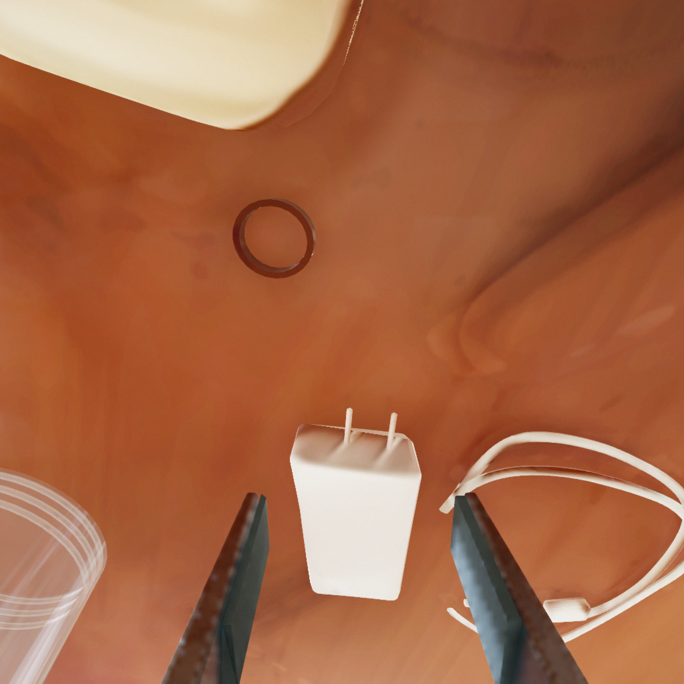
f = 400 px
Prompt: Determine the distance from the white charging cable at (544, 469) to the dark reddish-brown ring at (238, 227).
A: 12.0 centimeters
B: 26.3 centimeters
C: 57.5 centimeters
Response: A

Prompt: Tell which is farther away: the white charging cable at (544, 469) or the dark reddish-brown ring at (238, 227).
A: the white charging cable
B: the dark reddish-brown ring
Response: A

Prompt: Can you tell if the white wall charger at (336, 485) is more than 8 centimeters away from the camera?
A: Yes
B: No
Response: A

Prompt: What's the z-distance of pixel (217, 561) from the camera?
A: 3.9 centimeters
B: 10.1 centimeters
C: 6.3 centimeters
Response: B

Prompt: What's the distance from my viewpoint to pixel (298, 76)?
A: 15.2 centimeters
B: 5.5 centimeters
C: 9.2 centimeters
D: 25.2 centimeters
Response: C

